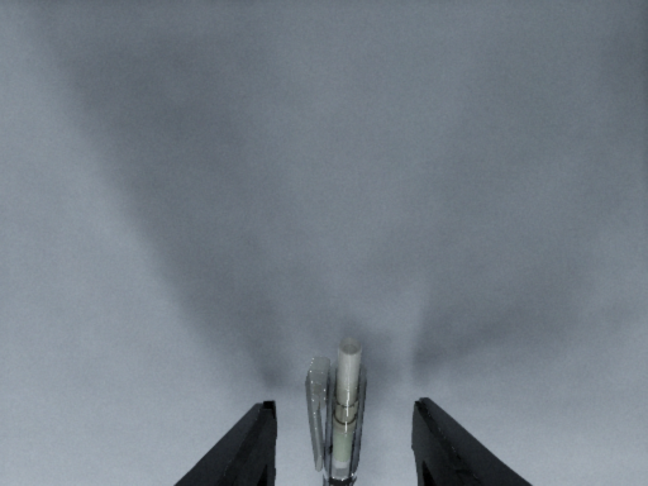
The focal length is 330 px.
From where the camera sits, does the clear pen at 347,418 lie nearer than the surface at 311,466?
yes
From where the camera sits, does the surface at 572,391 lie nearer than the surface at 467,191?
no
From where the camera sits, does the surface at 87,420 lie nearer than the surface at 443,438?
no
